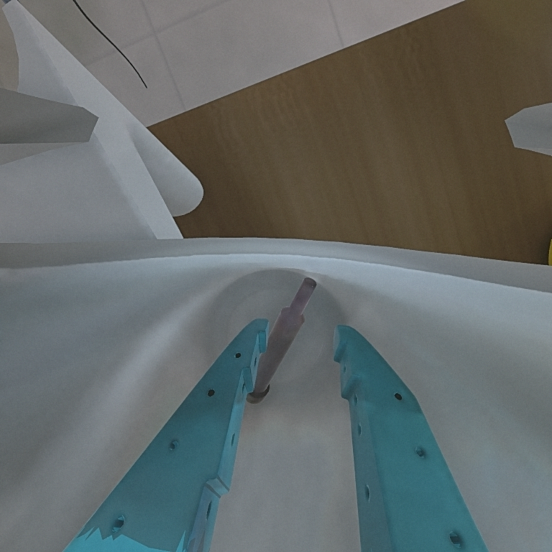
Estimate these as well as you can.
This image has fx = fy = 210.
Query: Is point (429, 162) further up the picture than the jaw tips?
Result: Yes.
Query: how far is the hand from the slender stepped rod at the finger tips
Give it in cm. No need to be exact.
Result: About 4 cm.
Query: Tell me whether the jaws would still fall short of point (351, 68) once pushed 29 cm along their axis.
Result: No.
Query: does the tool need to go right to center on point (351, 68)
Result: Yes.
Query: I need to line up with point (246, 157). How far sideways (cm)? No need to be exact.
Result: Left: 4 cm.
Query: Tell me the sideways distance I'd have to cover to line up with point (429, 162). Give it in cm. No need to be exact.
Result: Right: 6 cm.
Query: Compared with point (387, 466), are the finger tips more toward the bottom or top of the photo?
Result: Top.
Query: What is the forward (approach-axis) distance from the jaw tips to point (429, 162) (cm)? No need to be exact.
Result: About 10 cm.
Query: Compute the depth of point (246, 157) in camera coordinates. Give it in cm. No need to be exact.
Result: About 12 cm.
